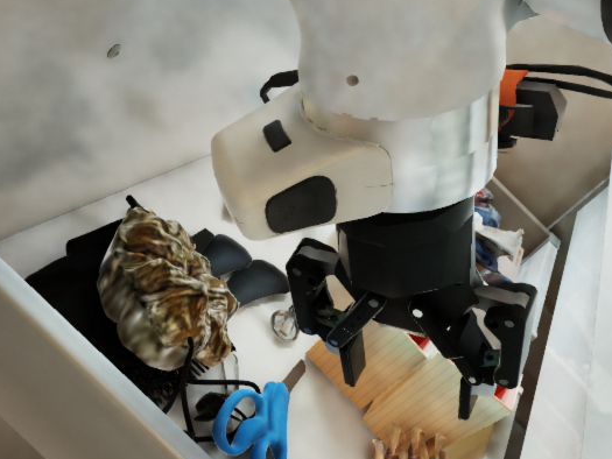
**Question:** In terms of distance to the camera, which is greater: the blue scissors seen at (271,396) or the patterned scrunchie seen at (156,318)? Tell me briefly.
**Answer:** The blue scissors.

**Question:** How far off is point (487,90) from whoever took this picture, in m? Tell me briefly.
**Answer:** Around 0.279 m.

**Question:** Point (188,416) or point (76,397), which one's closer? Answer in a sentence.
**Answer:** The closer one is point (76,397).

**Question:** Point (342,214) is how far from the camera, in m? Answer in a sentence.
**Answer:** It's about 0.297 m away.

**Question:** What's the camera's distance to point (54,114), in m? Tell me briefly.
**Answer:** 0.375 m, roughly.

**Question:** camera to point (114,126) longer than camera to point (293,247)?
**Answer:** no

